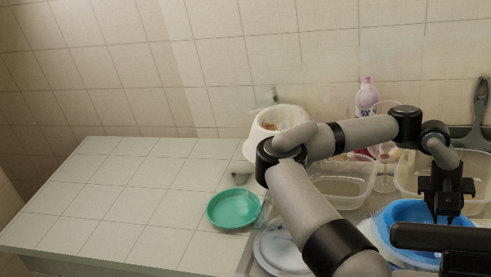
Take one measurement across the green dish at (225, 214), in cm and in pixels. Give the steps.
Physical size ≈ 15.4 cm
Edge pixels: (205, 208), (260, 208)
Size in pixels = 260 - 205 = 55 px
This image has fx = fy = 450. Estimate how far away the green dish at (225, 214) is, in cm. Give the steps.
Distance = focal length * physical size / size in pixels = 450 * 15.4 / 55 = 126.0 cm
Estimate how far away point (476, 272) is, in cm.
51.0
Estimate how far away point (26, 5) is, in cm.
148.9
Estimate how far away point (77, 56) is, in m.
1.563
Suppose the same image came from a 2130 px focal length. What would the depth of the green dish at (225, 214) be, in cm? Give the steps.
Distance = focal length * physical size / size in pixels = 2130 * 15.4 / 55 = 596.4 cm
